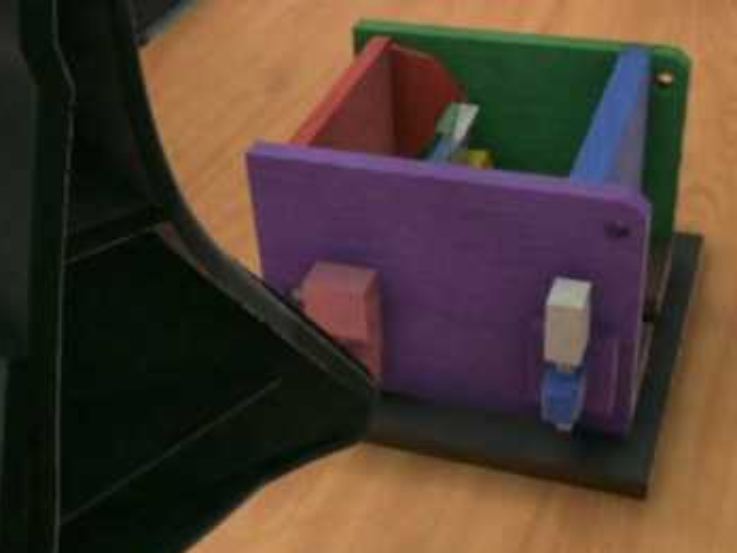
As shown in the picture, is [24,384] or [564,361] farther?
[564,361]

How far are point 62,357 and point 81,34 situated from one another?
0.051 metres

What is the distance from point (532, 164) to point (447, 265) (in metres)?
0.113

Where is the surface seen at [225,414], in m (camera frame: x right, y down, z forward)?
(-0.022, 0.021, 0.179)

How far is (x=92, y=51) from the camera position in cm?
13.3

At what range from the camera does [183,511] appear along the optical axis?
187 millimetres

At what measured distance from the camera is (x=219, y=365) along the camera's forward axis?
0.184 m

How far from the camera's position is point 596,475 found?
409 millimetres

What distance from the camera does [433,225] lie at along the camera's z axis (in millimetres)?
398

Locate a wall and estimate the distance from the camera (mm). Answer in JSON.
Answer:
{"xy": [623, 96], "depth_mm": 426}

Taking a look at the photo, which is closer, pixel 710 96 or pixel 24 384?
pixel 24 384

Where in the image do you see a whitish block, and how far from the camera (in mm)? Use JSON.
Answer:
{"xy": [566, 340], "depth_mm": 378}

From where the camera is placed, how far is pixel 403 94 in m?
0.496

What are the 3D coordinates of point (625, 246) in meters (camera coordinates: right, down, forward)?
(0.084, -0.010, 0.376)

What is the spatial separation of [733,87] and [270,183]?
0.359m

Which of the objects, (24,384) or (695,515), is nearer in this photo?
(24,384)

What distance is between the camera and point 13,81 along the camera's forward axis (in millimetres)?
128

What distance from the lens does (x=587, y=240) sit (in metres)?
0.380

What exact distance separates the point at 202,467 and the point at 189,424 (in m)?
0.021
